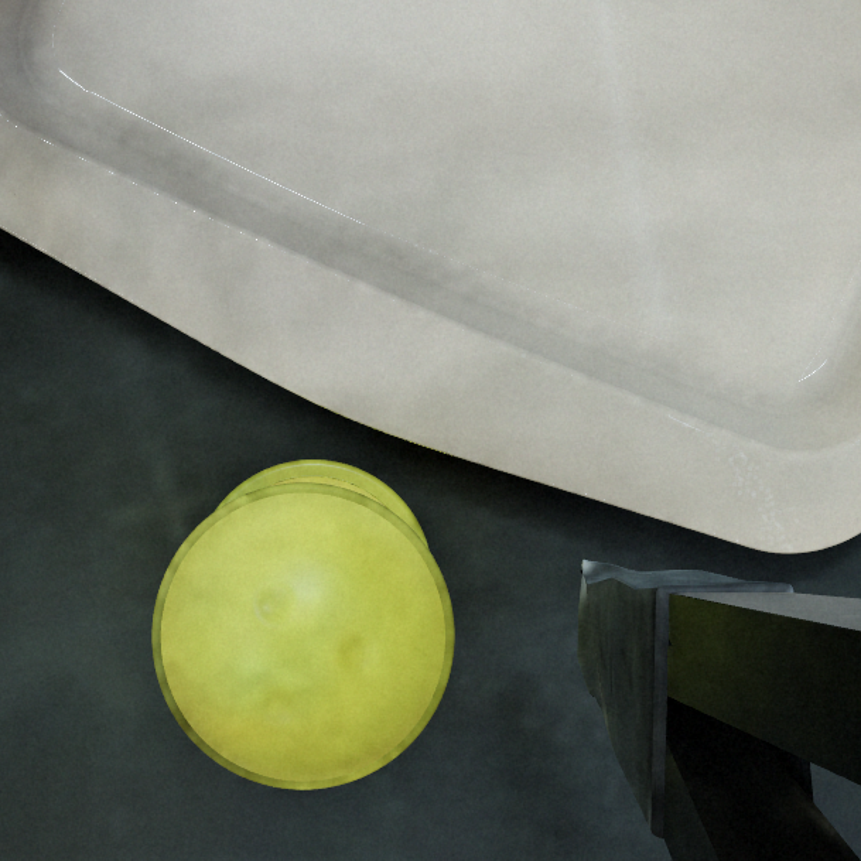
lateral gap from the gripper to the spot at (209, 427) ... left by 1.3cm
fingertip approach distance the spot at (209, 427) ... 4.0cm
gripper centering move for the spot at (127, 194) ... left by 2.3cm and up by 4.1cm
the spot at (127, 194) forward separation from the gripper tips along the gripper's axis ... 3.6cm
